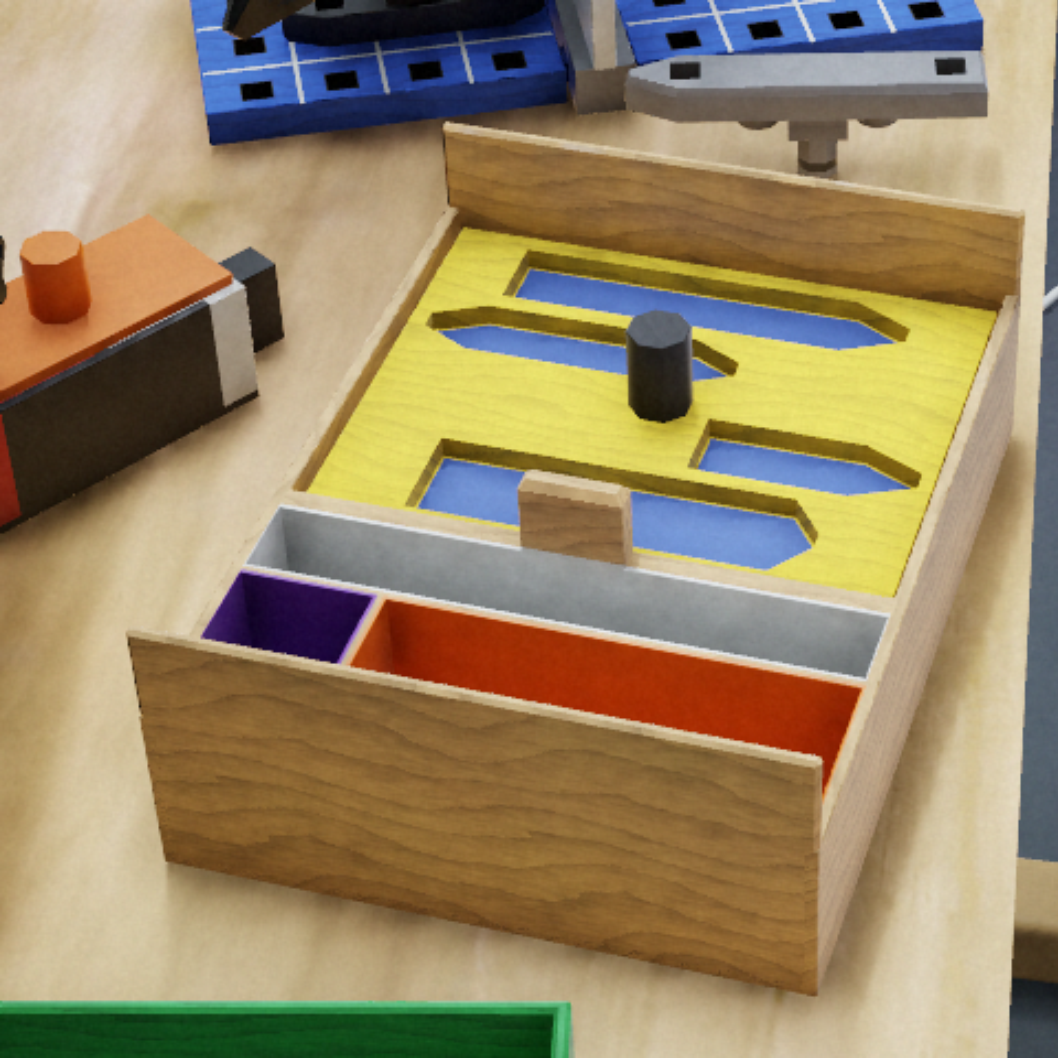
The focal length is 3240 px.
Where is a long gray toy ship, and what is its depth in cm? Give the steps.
Position in the image: (770, 84)
Edges: (659, 118), (987, 112)
Apparent span = sqrt((987 - 659)**2 + (118 - 112)**2) = 328 px
True span ~ 8.1 cm
Distance = focal length * true span / apparent span = 3240 * 8.1 / 328 = 80.0 cm
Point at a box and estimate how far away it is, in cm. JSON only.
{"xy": [179, 333], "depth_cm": 72.9}
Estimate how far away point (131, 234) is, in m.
0.747
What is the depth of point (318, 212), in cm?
81.5
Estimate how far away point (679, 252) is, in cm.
73.5
